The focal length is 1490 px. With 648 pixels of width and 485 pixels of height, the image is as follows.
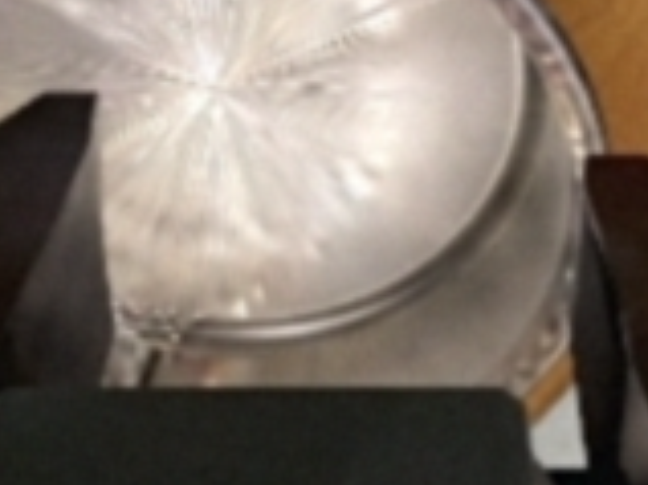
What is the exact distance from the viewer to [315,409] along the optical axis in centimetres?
7.7

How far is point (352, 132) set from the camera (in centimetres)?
20.1

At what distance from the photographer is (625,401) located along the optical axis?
113 mm

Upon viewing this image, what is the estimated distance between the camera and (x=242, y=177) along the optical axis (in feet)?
0.679

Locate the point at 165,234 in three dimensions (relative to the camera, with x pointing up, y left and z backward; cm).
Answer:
(0.1, 2.2, -21.4)

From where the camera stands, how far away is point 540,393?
9.10 inches

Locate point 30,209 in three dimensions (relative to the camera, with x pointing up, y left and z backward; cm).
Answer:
(0.3, 2.6, -13.2)

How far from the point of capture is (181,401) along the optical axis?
0.256 ft

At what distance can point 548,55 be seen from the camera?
158 mm

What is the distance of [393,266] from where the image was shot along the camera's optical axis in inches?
8.48

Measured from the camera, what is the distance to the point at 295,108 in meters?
0.199

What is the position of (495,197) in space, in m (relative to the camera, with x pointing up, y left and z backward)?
(0.006, -0.024, -0.206)
